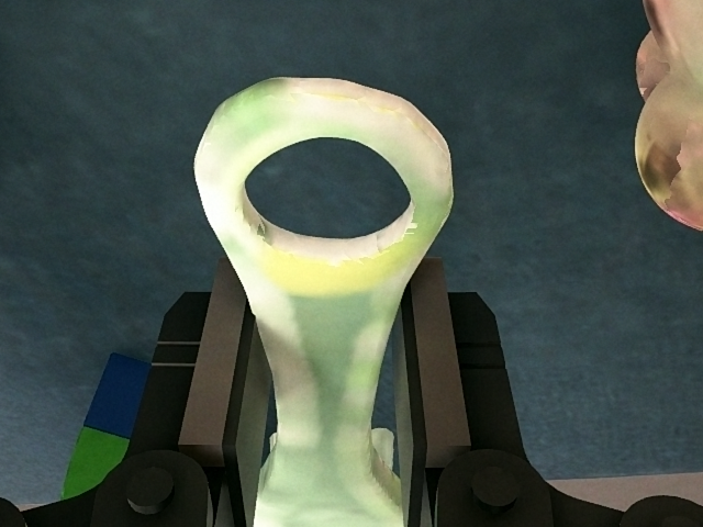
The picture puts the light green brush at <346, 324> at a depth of 0.113 m.
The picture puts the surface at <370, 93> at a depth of 0.087 m.
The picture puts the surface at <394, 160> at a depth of 0.091 m.
